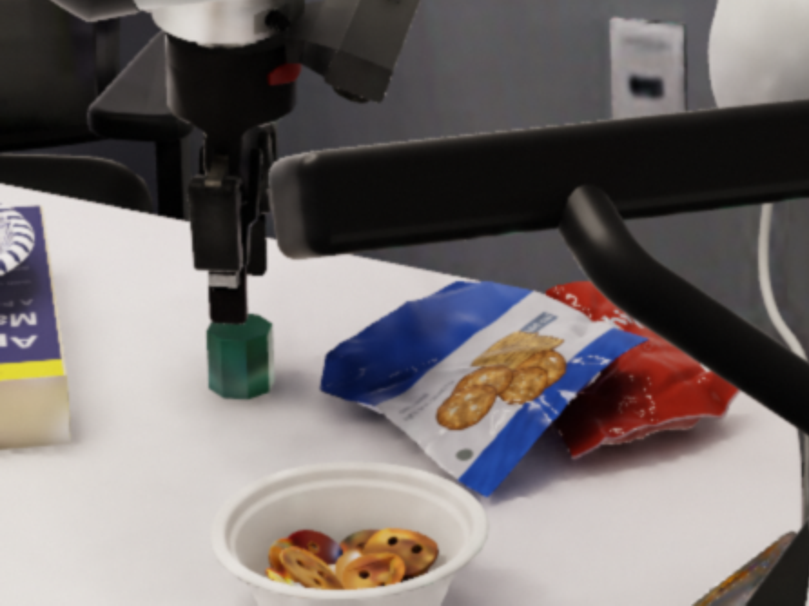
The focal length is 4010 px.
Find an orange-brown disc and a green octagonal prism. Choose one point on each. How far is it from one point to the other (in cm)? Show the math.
Orange-brown disc: at (407, 556), depth ≈ 212.6 cm
Green octagonal prism: at (251, 363), depth ≈ 236.3 cm
Difference across the image ≈ 14.1 cm
Depth difference = 236.3 - 212.6 = 23.7 cm
Total distance = sqrt(difference across the image^2 + depth difference^2) = sqrt(14.1^2 + 23.7^2) = 27.6 cm
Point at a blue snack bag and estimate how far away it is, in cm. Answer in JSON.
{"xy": [472, 381], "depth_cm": 231.4}
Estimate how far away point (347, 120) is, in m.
3.806
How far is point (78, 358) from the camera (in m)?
2.423
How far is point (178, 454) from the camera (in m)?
2.310
